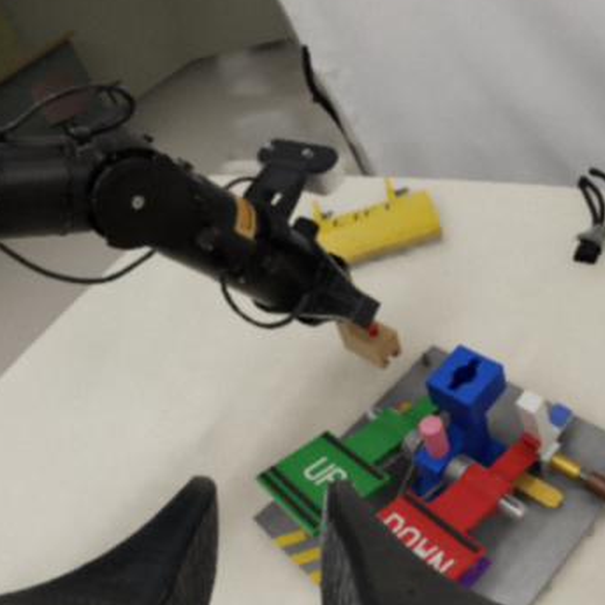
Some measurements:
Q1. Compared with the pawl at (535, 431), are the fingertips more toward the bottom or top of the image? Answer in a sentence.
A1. The fingertips are nearer the bottom of the image than the pawl at (535, 431).

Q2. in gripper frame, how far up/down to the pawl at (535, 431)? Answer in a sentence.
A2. The up/down offset of the pawl at (535, 431) from the tool axis, in the gripper frame, is 3.1 in down.

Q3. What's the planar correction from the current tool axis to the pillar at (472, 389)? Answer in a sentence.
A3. The sideways and vertical offset from the gripper's axis to the pillar at (472, 389) is 4.6 in right and 1.9 in down.

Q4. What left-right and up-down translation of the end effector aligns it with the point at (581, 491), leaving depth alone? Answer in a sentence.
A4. I'd say 8.2 in right and 4.9 in down.

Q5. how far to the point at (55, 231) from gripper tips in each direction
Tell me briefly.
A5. About 4.7 in left, 1.9 in up and 7.0 in forward.

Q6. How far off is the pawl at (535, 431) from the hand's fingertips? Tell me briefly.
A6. 10.5 in.

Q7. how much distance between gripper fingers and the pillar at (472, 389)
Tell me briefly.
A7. roughly 9.3 in

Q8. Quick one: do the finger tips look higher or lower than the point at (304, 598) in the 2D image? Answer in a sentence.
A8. In the 2D image, the finger tips appear higher than the point at (304, 598).

